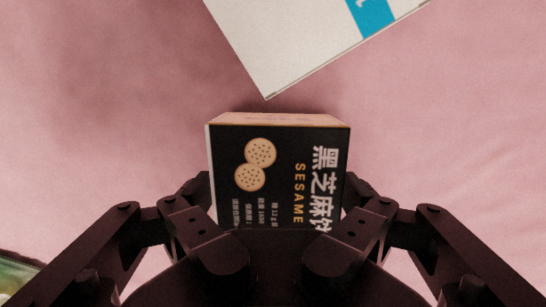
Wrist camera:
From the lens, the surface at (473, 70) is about sixteen centimetres away.
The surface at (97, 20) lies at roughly fifteen centimetres from the camera.
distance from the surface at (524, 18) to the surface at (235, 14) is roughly nineteen centimetres
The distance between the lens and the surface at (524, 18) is fifteen centimetres.
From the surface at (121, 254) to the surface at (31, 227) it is nineteen centimetres.
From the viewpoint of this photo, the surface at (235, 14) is eleven centimetres away.
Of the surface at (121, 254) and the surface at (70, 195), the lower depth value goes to the surface at (121, 254).
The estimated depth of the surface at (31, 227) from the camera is twenty-one centimetres.
